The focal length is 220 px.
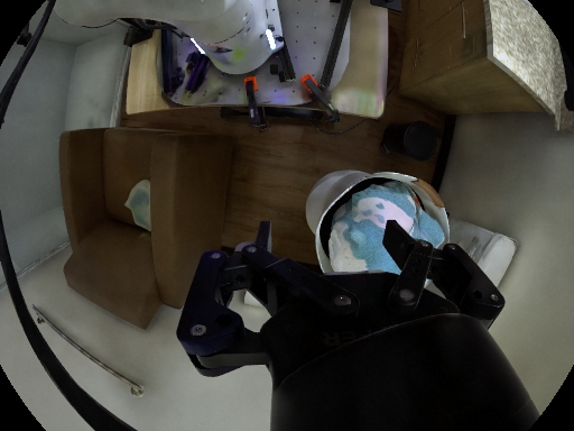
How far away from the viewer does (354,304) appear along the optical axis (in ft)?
0.232

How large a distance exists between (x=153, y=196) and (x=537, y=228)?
4.502ft

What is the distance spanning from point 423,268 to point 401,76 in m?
1.409

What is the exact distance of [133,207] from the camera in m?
0.889

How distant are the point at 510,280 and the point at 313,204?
0.862 meters

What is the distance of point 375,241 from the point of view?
0.486m

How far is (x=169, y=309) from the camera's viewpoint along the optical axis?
2.865ft

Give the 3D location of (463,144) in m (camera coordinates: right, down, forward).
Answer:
(0.988, -0.398, 0.927)

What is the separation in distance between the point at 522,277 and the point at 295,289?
0.951 meters

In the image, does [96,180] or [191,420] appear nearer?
[191,420]

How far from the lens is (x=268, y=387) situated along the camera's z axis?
63.3cm

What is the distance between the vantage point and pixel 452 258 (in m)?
0.102

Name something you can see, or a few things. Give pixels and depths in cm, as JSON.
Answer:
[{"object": "black bin", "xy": [412, 136], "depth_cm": 90.4}, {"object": "white basket", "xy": [314, 207], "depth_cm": 79.9}, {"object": "brown armchair", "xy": [182, 184], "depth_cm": 69.9}, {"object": "toilet tank lid", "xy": [493, 265], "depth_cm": 54.0}]

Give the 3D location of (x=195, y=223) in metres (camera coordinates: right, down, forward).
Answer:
(-0.387, 0.036, 0.889)

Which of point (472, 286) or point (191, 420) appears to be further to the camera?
point (191, 420)

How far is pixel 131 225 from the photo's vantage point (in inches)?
40.09

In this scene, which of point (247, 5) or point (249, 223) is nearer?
point (247, 5)

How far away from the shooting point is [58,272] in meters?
0.762
